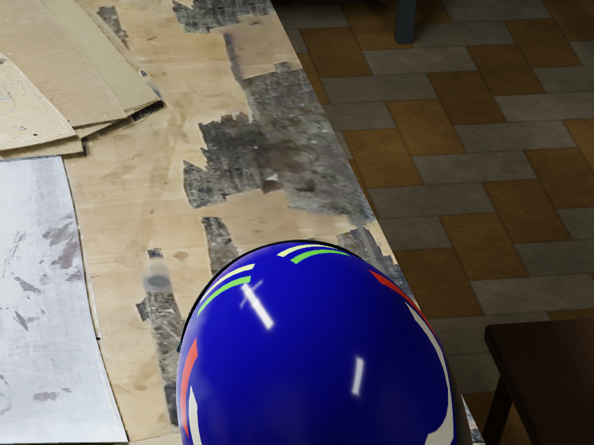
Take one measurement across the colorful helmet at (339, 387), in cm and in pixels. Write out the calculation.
True span ≈ 24.1 cm
Edge pixels: (176, 387), (459, 387)
Span in pixels = 459 - 176 = 283 px
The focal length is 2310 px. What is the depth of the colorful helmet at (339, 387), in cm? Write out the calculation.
Depth = focal length × true span / span in pixels = 2310 × 24.1 / 283 = 196.7 cm
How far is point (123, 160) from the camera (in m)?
2.634
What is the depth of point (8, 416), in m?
2.190
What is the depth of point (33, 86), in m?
2.733
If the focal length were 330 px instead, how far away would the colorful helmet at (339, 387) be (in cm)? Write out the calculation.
Depth = focal length × true span / span in pixels = 330 × 24.1 / 283 = 28.1 cm
